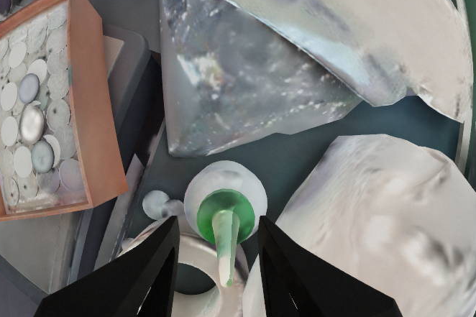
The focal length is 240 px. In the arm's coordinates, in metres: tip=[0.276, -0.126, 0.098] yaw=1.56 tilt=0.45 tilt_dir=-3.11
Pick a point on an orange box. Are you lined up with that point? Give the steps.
Orange box: at (96, 131)
Spot straight below the gripper: (219, 213)
Offset right in the picture ≈ -0.097 m
Offset up in the picture ≈ 0.051 m
Picture right, in the arm's axes = (cos(yaw), sin(yaw)) = (cos(1.56), sin(1.56)) = (0.011, 1.000)
Picture up, in the arm's axes = (-sin(yaw), cos(yaw)) = (-1.000, 0.011)
Move = offset right * picture right + offset up * picture up = -0.097 * (0.011, 1.000) + 0.051 * (-1.000, 0.011) = (-0.052, -0.096) m
Goal = tip + move = (0.276, -0.126) + (-0.052, -0.096) = (0.224, -0.222) m
Distance to move = sqrt((-0.052)^2 + (-0.096)^2) = 0.109 m
Lined up (within 0.02 m)? 0.109 >= 0.02, so no
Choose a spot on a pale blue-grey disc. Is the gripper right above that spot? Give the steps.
Pale blue-grey disc: at (41, 160)
Spot straight below the gripper: (219, 213)
Offset right in the picture ≈ -0.138 m
Offset up in the picture ≈ 0.027 m
Picture right, in the arm's axes = (cos(yaw), sin(yaw)) = (cos(1.56), sin(1.56)) = (0.011, 1.000)
Picture up, in the arm's axes = (-sin(yaw), cos(yaw)) = (-1.000, 0.011)
Move = offset right * picture right + offset up * picture up = -0.138 * (0.011, 1.000) + 0.027 * (-1.000, 0.011) = (-0.029, -0.138) m
Goal = tip + move = (0.276, -0.126) + (-0.029, -0.138) = (0.247, -0.264) m
Distance to move = sqrt((-0.029)^2 + (-0.138)^2) = 0.141 m
Lined up (within 0.02 m)? 0.141 >= 0.02, so no
